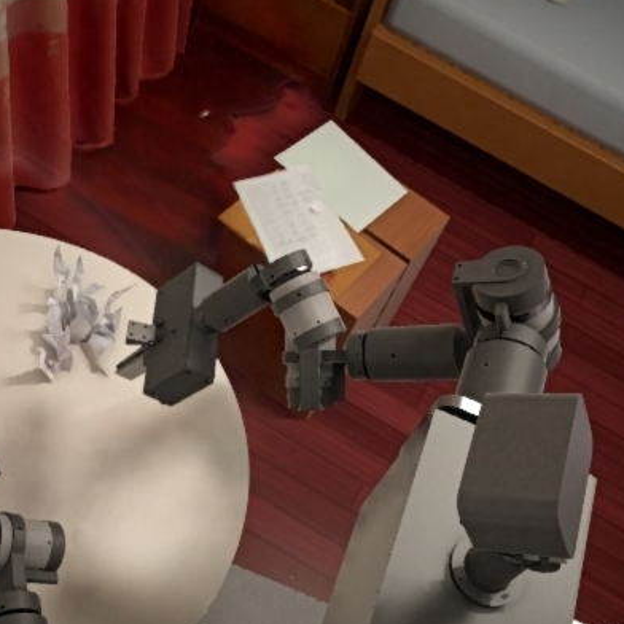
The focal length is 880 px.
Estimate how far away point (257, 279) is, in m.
0.974
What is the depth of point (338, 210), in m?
2.007
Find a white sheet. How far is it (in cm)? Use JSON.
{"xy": [357, 196], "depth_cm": 204.3}
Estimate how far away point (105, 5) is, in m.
2.124
